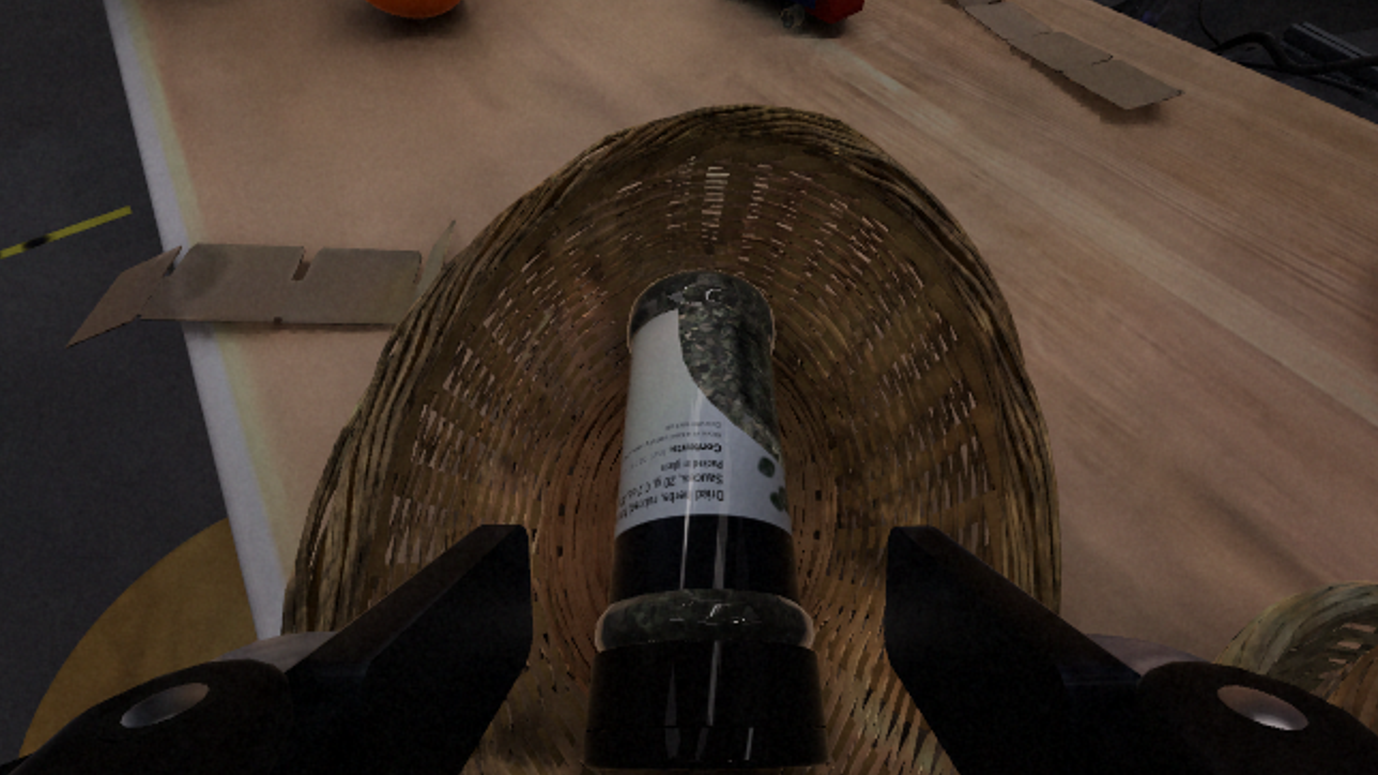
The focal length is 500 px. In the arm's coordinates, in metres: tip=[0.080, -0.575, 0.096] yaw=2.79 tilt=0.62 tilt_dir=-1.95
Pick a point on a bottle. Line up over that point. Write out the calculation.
Bottle: at (722, 581)
Spot straight below the gripper: (704, 592)
Error right in the picture ~ 0.003 m
Error up in the picture ~ 0.002 m
Picture right, in the arm's axes = (cos(yaw), sin(yaw)) = (cos(2.79), sin(2.79)) = (-0.939, 0.344)
Picture up, in the arm's axes = (-sin(yaw), cos(yaw)) = (-0.344, -0.939)
Move = error right * picture right + error up * picture up = 0.003 * (-0.939, 0.344) + 0.002 * (-0.344, -0.939) = (-0.004, -0.001) m
Target = tip + move = (0.080, -0.575) + (-0.004, -0.001) = (0.076, -0.576) m
Length of the move = sqrt((-0.004)**2 + (-0.001)**2) = 0.004 m
Lined up before the move (within 0.02 m)? 0.004 < 0.02, so yes
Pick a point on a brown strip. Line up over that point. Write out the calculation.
Brown strip: at (232, 268)
Spot straight below the gripper: (704, 592)
Error right in the picture ~ -0.196 m
Error up in the picture ~ 0.137 m
Picture right, in the arm's axes = (cos(yaw), sin(yaw)) = (cos(2.79), sin(2.79)) = (-0.939, 0.344)
Picture up, in the arm's axes = (-sin(yaw), cos(yaw)) = (-0.344, -0.939)
Move = error right * picture right + error up * picture up = -0.196 * (-0.939, 0.344) + 0.137 * (-0.344, -0.939) = (0.137, -0.196) m
Target = tip + move = (0.080, -0.575) + (0.137, -0.196) = (0.217, -0.771) m
Length of the move = sqrt(0.137**2 + (-0.196)**2) = 0.239 m
Lined up before the move (within 0.02 m)? 0.239 >= 0.02, so no
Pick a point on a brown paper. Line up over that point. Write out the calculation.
Brown paper: at (1032, 33)
Spot straight below the gripper: (704, 592)
Error right in the picture ~ 0.226 m
Error up in the picture ~ 0.371 m
Picture right, in the arm's axes = (cos(yaw), sin(yaw)) = (cos(2.79), sin(2.79)) = (-0.939, 0.344)
Picture up, in the arm's axes = (-sin(yaw), cos(yaw)) = (-0.344, -0.939)
Move = error right * picture right + error up * picture up = 0.226 * (-0.939, 0.344) + 0.371 * (-0.344, -0.939) = (-0.340, -0.271) m
Target = tip + move = (0.080, -0.575) + (-0.340, -0.271) = (-0.260, -0.846) m
Length of the move = sqrt((-0.340)**2 + (-0.271)**2) = 0.435 m
Lined up before the move (within 0.02 m)? 0.435 >= 0.02, so no
